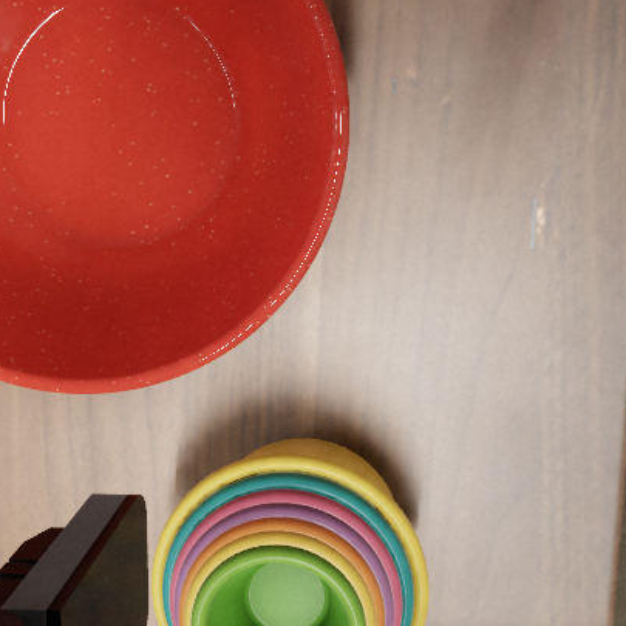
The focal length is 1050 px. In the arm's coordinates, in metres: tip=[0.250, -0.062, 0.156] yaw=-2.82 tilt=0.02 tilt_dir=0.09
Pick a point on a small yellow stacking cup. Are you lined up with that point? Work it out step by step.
Small yellow stacking cup: pixel (238, 546)
Where the gripper would land: (406, 295)
Gap right in the image ≈ -0.046 m
Gap up in the image ≈ -0.061 m
Image right, in the arm's axes = (cos(yaw), sin(yaw)) = (cos(-2.82), sin(-2.82)) = (-0.949, -0.316)
Image up, in the arm's axes = (-sin(yaw), cos(yaw)) = (0.316, -0.949)
Move = gap right · image right + gap up · image up = -0.046 · (-0.949, -0.316) + (-0.061) · (0.316, -0.949) = (0.024, 0.072) m
Target = tip + move = (0.250, -0.062) + (0.024, 0.072) = (0.274, 0.010) m
Length of the move = √(0.024² + 0.072²) = 0.076 m
Lined up (within 0.02 m)? 0.076 ≥ 0.02, so no
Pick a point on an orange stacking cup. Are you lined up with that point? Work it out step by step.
Orange stacking cup: pixel (280, 521)
Where the gripper would land: (406, 295)
Gap right in the image ≈ -0.034 m
Gap up in the image ≈ -0.055 m
Image right, in the arm's axes = (cos(yaw), sin(yaw)) = (cos(-2.82), sin(-2.82)) = (-0.949, -0.316)
Image up, in the arm's axes = (-sin(yaw), cos(yaw)) = (0.316, -0.949)
Move = gap right · image right + gap up · image up = -0.034 · (-0.949, -0.316) + (-0.055) · (0.316, -0.949) = (0.015, 0.063) m
Target = tip + move = (0.250, -0.062) + (0.015, 0.063) = (0.265, 0.001) m
Length of the move = √(0.015² + 0.063²) = 0.065 m
Lined up (within 0.02 m)? 0.065 ≥ 0.02, so no
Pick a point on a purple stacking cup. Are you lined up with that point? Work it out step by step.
Purple stacking cup: pixel (322, 518)
Where the gripper would land: (406, 295)
Gap right in the image ≈ -0.022 m
Gap up in the image ≈ -0.055 m
Image right, in the arm's axes = (cos(yaw), sin(yaw)) = (cos(-2.82), sin(-2.82)) = (-0.949, -0.316)
Image up, in the arm's axes = (-sin(yaw), cos(yaw)) = (0.316, -0.949)
Move = gap right · image right + gap up · image up = -0.022 · (-0.949, -0.316) + (-0.055) · (0.316, -0.949) = (0.003, 0.059) m
Target = tip + move = (0.250, -0.062) + (0.003, 0.059) = (0.253, -0.003) m
Length of the move = √(0.003² + 0.059²) = 0.059 m
Lined up (within 0.02 m)? 0.059 ≥ 0.02, so no
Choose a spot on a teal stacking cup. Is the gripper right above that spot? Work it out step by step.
Teal stacking cup: pixel (359, 501)
Where the gripper would land: (406, 295)
Gap right in the image ≈ -0.012 m
Gap up in the image ≈ -0.053 m
Image right, in the arm's axes = (cos(yaw), sin(yaw)) = (cos(-2.82), sin(-2.82)) = (-0.949, -0.316)
Image up, in the arm's axes = (-sin(yaw), cos(yaw)) = (0.316, -0.949)
Move = gap right · image right + gap up · image up = -0.012 · (-0.949, -0.316) + (-0.053) · (0.316, -0.949) = (-0.005, 0.054) m
Target = tip + move = (0.250, -0.062) + (-0.005, 0.054) = (0.245, -0.008) m
Length of the move = √((-0.005)² + 0.054²) = 0.054 m
Lined up (within 0.02 m)? 0.054 ≥ 0.02, so no
